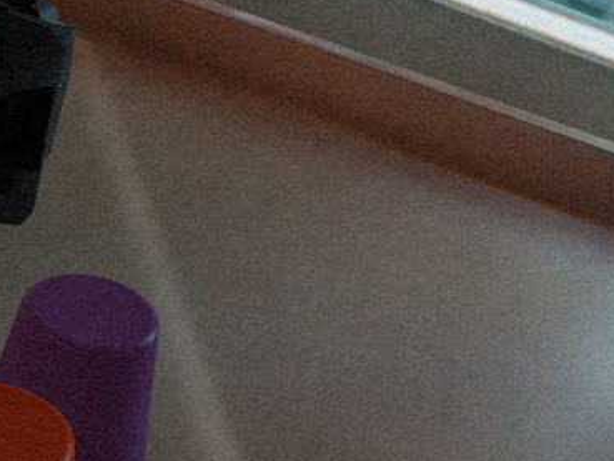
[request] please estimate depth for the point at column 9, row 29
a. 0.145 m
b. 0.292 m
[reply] b
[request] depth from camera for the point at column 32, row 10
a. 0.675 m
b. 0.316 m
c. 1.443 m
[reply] b
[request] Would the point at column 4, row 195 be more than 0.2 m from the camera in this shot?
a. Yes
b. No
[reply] a
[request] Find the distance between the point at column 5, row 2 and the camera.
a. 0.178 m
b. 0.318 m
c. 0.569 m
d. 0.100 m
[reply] b
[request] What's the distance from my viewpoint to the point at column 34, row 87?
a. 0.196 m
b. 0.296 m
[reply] b
